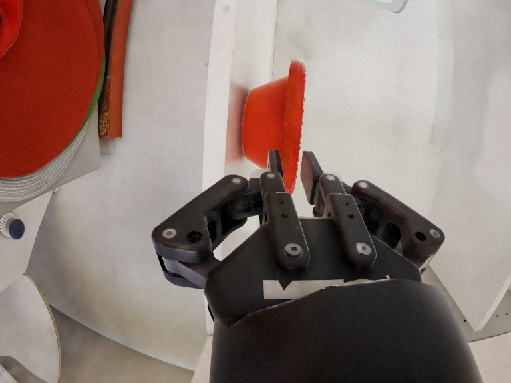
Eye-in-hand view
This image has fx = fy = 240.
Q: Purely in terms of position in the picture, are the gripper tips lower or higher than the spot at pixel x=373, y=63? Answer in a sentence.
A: In the picture, the gripper tips appear lower than the spot at pixel x=373, y=63.
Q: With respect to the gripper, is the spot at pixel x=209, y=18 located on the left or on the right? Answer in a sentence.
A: With the gripper as reference, the spot at pixel x=209, y=18 sits to the left.
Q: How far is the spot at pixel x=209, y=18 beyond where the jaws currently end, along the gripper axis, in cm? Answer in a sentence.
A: The axial distance from the jaws to the spot at pixel x=209, y=18 is 39 centimeters.
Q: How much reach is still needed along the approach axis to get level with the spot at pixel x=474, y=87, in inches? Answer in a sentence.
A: Along where the gripper points, the separation between its tips and the spot at pixel x=474, y=87 is 8 inches.
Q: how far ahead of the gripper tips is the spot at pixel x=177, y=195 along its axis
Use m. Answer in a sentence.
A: In the gripper's forward direction, the gap from the tips to the spot at pixel x=177, y=195 measures 0.30 meters.
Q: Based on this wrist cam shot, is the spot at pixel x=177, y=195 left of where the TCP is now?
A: Yes
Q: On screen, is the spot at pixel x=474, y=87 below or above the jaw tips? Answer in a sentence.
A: The spot at pixel x=474, y=87 appears above the jaw tips in the picture.
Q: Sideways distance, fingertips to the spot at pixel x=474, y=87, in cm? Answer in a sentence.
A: The arm's lateral step to align the jaws with the spot at pixel x=474, y=87 is 38 centimeters right.
